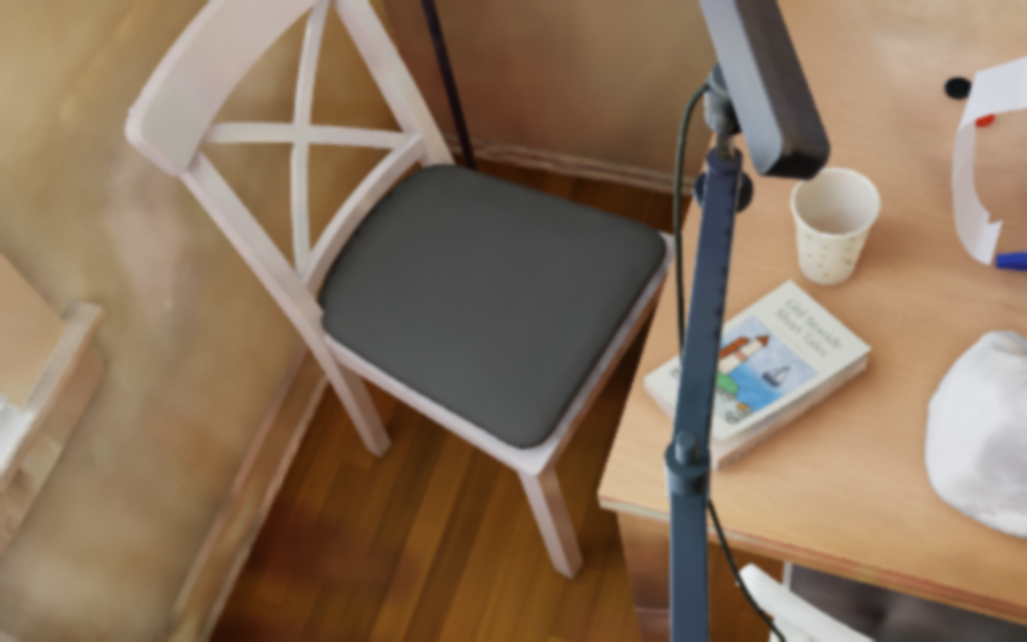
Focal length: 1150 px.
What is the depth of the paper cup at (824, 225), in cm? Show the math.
True span ~ 12.4 cm
Edges: (803, 272), (850, 170)
Span in pixels = sqrt((850 - 803)**2 + (272 - 170)**2) = 112 px
Distance = focal length * true span / span in pixels = 1150 * 12.4 / 112 = 127.3 cm
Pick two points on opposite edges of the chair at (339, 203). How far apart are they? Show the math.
True span ~ 70.5 cm
Edges: (159, 64), (595, 400)
Span in pixels = sqrt((595 - 159)**2 + (400 - 64)**2) = 550 px
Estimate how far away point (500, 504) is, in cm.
199.1
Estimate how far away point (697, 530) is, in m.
0.650
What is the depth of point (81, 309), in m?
1.446
